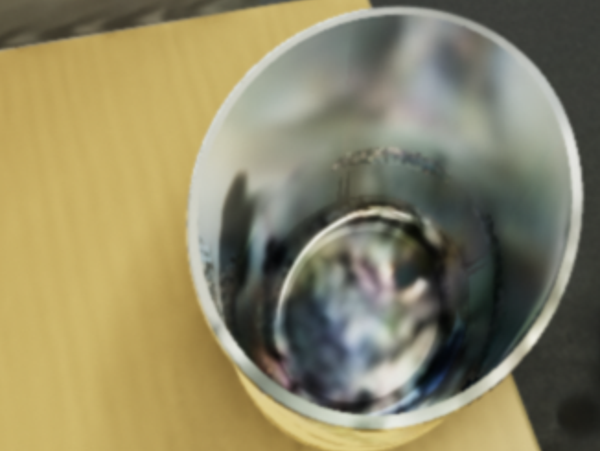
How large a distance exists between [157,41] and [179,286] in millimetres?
76

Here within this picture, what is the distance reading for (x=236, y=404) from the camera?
0.768ft

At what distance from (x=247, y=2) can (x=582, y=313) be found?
33.35 inches

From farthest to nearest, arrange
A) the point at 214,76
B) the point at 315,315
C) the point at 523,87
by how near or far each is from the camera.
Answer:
the point at 214,76, the point at 315,315, the point at 523,87

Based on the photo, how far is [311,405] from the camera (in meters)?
0.17

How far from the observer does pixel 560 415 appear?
39.96 inches

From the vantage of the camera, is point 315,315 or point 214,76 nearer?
point 315,315

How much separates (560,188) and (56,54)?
0.486 feet

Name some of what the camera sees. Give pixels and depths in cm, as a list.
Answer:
- shiny metal cup [407,238]: 25.6 cm

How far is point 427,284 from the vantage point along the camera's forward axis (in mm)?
249

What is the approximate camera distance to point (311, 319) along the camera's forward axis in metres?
0.24

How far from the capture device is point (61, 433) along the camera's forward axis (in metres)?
0.23

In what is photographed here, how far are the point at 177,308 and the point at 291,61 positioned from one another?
2.68 inches

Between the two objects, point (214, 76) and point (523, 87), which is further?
point (214, 76)

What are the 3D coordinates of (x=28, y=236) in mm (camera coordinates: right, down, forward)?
(-66, 3, 255)

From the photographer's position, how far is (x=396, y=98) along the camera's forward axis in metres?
0.24

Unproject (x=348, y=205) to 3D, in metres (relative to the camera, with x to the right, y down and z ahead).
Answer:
(0.012, -0.005, 0.258)

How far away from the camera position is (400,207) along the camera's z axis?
10.16 inches
